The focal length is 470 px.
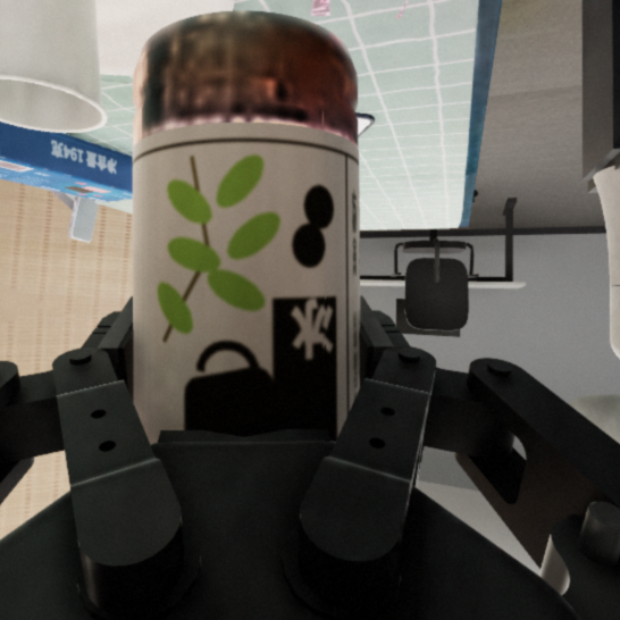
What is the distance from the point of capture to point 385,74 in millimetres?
363

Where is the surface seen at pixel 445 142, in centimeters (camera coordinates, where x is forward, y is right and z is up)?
(52.0, 14.6, 18.4)

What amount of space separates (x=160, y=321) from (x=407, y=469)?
0.209ft

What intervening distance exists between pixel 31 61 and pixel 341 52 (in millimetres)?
165

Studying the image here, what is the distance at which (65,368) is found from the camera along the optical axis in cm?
10.1

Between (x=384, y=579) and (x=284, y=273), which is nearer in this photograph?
(x=384, y=579)

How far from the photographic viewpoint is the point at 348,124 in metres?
0.116

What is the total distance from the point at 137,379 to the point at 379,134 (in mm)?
451

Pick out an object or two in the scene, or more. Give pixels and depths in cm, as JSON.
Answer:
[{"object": "white paper cup", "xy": [30, 11], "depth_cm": 19.6}]

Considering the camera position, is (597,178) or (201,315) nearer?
(201,315)

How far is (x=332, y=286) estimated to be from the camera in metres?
0.113

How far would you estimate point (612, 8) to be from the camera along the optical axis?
54.8 cm

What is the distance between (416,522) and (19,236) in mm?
1238

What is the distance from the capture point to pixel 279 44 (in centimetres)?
10.1

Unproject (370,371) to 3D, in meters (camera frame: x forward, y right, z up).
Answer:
(0.123, 0.015, -0.015)

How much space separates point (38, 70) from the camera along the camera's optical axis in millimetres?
197

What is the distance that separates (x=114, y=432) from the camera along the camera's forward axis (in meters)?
0.075

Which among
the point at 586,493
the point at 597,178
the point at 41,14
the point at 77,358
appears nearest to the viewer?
the point at 586,493
